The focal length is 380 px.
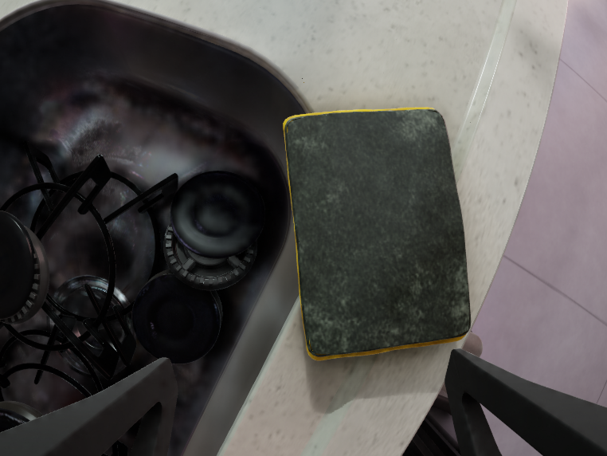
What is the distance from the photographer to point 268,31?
18.8 cm

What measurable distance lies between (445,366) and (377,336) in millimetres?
55

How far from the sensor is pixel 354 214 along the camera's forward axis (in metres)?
0.164

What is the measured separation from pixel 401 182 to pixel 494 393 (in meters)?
0.106

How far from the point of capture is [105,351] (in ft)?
0.775

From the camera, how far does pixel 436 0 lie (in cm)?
19.9

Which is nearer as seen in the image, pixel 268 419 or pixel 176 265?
pixel 268 419

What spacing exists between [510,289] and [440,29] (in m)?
1.066

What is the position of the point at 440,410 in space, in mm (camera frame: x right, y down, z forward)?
(302, 390, 722)

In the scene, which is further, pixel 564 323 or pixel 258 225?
pixel 564 323

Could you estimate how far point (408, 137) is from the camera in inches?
6.62

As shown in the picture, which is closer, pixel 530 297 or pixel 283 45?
pixel 283 45

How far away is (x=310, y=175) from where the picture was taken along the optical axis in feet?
0.543

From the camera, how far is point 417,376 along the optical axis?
0.180 m

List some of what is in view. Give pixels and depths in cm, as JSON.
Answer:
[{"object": "small burner cap", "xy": [162, 324], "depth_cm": 27.9}, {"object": "black burner", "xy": [208, 273], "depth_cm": 28.2}, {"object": "stove grate", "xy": [98, 174], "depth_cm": 23.5}]

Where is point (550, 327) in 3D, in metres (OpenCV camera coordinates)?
(0.837, 0.317, 1.063)

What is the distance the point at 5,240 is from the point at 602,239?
1590 mm

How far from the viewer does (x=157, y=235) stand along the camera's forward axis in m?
0.299
